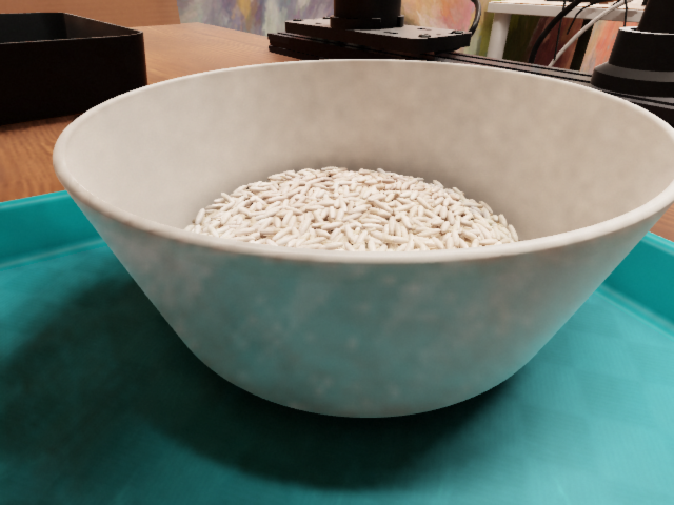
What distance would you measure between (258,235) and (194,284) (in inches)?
2.27

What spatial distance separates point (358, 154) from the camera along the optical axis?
0.150 metres

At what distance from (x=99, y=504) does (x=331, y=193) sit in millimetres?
91

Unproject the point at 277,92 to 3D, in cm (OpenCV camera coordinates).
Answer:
(-2.0, -5.4, 13.7)

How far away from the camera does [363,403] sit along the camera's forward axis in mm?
68

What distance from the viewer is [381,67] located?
0.139 m

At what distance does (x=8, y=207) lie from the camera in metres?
0.127

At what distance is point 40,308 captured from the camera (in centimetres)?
10.9

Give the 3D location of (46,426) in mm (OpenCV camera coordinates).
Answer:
(-56, 34, 80)

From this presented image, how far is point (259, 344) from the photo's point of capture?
0.058 m

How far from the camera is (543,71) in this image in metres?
0.289

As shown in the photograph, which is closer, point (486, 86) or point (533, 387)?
point (533, 387)

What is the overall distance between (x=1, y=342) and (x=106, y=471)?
0.051 meters

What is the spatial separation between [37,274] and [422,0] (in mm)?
1241

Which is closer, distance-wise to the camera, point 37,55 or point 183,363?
point 183,363

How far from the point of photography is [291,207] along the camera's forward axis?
0.118m
